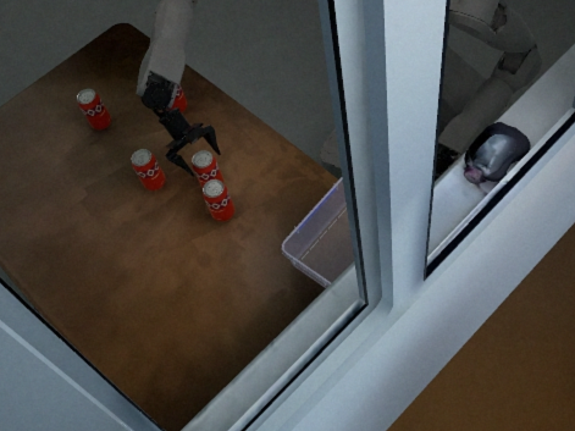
The vector from the spot at (297, 289) to the red can at pixel (214, 197) has a length of 0.31 m.
The image puts the spot at (297, 289) at a depth of 1.68 m.
Seen from the camera, the red can at pixel (214, 197) lies at a depth of 1.71 m.
Comparing the spot at (224, 4) and the spot at (133, 291), the more distant object is the spot at (224, 4).
